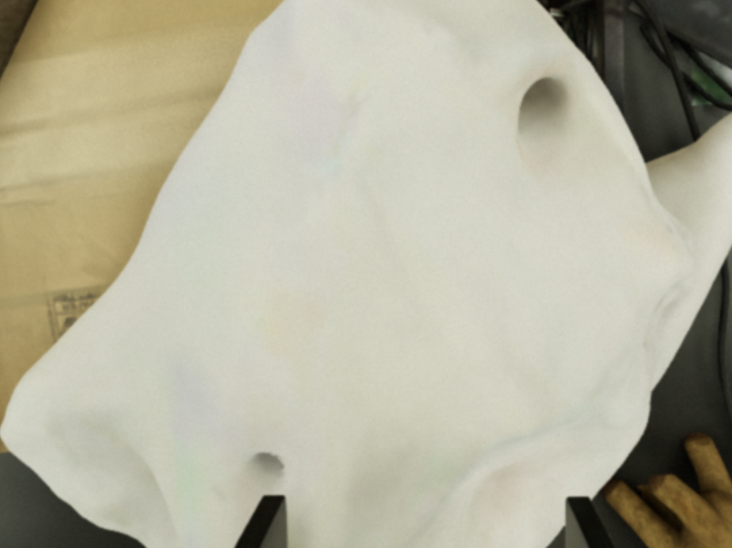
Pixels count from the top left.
displacement to the brown plush animal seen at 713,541, fingertip origin, gripper axes
(1) right 0.257 meters; up 0.217 meters; forward 0.260 meters (2) right 0.257 meters; down 0.217 meters; forward 0.260 meters (3) left 0.257 meters; up 0.217 meters; forward 0.260 meters (4) left 0.257 meters; down 0.217 meters; forward 0.260 meters
Answer:
2
What forward advance puts the fingertips level with point 318,38?
Answer:
0.027 meters
what correction lines the end effector up with point 318,38? horizontal and vertical
(1) right 0.039 meters; up 0.157 meters (2) right 0.039 meters; down 0.157 meters (3) left 0.039 meters; up 0.157 meters (4) left 0.039 meters; down 0.157 meters
Answer:
3
How far must I translate sideways so my jaws align with point 613,455?
(1) right 0.099 meters (2) left 0.099 meters
Answer:
1
